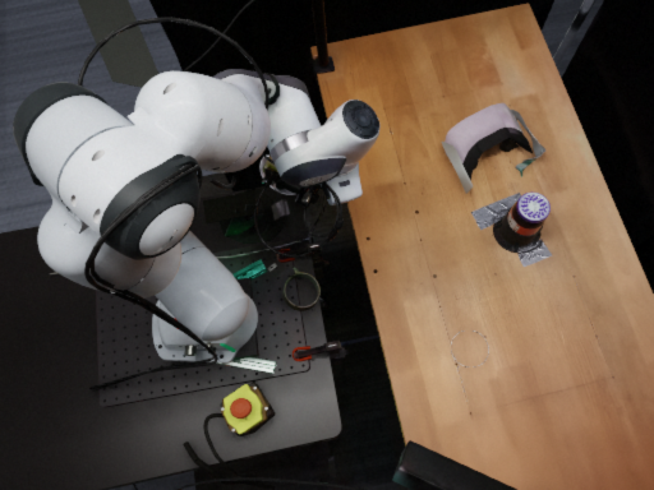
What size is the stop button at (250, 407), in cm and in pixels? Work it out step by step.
Actual size ≈ 9.2 cm
Edge pixels: (226, 423), (265, 398)
Size in pixels = √((265 − 226)² + (423 − 398)²) = 46 px
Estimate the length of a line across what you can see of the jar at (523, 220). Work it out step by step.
Actual size ≈ 7.1 cm
Edge pixels: (508, 212), (538, 229)
Size in pixels = √((538 − 508)² + (229 − 212)²) = 34 px
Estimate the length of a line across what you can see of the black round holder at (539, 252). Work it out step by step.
Actual size ≈ 16.5 cm
Edge pixels: (494, 202), (535, 262)
Size in pixels = √((535 − 494)² + (262 − 202)²) = 73 px
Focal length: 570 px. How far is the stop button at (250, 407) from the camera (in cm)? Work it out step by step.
Depth = focal length × actual size ÷ size in pixels = 570 × 9.2 ÷ 46 = 114.0 cm
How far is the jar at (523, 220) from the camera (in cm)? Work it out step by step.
Depth = focal length × actual size ÷ size in pixels = 570 × 7.1 ÷ 34 = 119.0 cm
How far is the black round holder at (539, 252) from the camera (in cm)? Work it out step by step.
Depth = focal length × actual size ÷ size in pixels = 570 × 16.5 ÷ 73 = 128.8 cm
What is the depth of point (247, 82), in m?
0.751
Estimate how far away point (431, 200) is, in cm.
133.0
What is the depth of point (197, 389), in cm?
121.5
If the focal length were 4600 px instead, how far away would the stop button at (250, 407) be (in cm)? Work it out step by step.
Depth = focal length × actual size ÷ size in pixels = 4600 × 9.2 ÷ 46 = 920.0 cm
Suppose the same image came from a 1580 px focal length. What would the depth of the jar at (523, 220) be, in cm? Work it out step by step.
Depth = focal length × actual size ÷ size in pixels = 1580 × 7.1 ÷ 34 = 329.9 cm
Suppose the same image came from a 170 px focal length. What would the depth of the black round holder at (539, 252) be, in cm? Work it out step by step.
Depth = focal length × actual size ÷ size in pixels = 170 × 16.5 ÷ 73 = 38.4 cm
